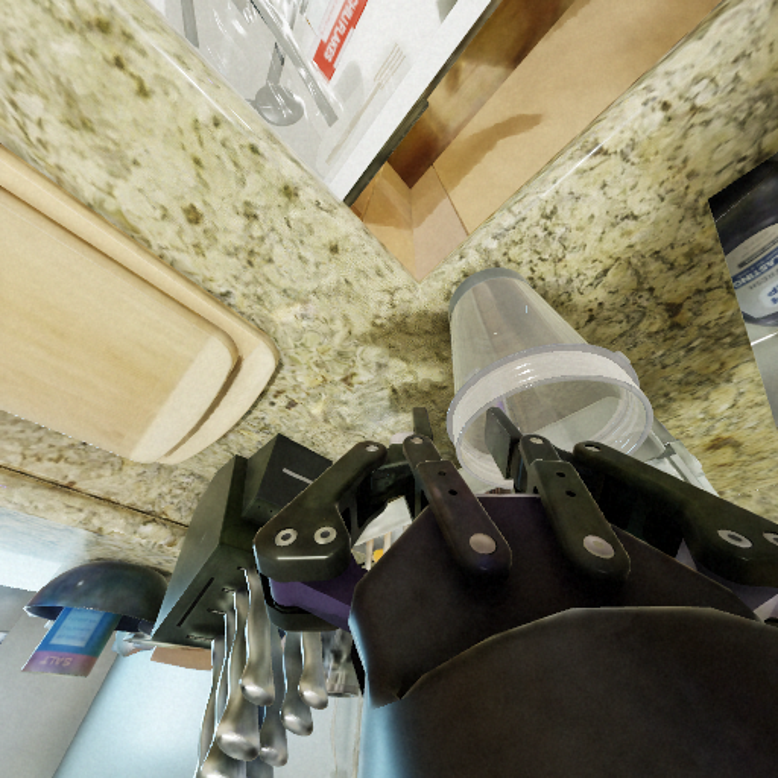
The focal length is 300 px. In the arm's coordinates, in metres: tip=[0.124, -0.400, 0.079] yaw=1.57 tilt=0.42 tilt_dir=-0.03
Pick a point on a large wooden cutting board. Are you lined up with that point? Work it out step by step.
Large wooden cutting board: pixel (37, 189)
Going straight down, the gripper lands at: (452, 410)
Error right in the image ≈ -0.294 m
Error up in the image ≈ 0.093 m
Image right, in the arm's axes = (cos(yaw), sin(yaw)) = (cos(1.57), sin(1.57)) = (0.001, 1.000)
Image up, in the arm's axes = (-sin(yaw), cos(yaw)) = (-1.000, 0.001)
Move = error right * image right + error up * image up = -0.294 * (0.001, 1.000) + 0.093 * (-1.000, 0.001) = (-0.093, -0.294) m
New position = tip + move = (0.124, -0.400) + (-0.093, -0.294) = (0.031, -0.694) m
Length of the move = sqrt((-0.093)^2 + (-0.294)^2) = 0.308 m
Lined up (within 0.02 m)? 0.308 >= 0.02, so no
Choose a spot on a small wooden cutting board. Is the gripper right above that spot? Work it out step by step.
Small wooden cutting board: pixel (142, 363)
Going straight down, the gripper lands at: (452, 410)
Error right in the image ≈ -0.290 m
Error up in the image ≈ -0.052 m, ignoring height (the point only appears above the landing spot because of the viewpoint)
Image right, in the arm's axes = (cos(yaw), sin(yaw)) = (cos(1.57), sin(1.57)) = (0.001, 1.000)
Image up, in the arm's axes = (-sin(yaw), cos(yaw)) = (-1.000, 0.001)
Move = error right * image right + error up * image up = -0.290 * (0.001, 1.000) + (-0.052) * (-1.000, 0.001) = (0.052, -0.290) m
New position = tip + move = (0.124, -0.400) + (0.052, -0.290) = (0.176, -0.690) m
Length of the move = sqrt(0.052^2 + (-0.290)^2) = 0.295 m
Lined up (within 0.02 m)? 0.295 >= 0.02, so no
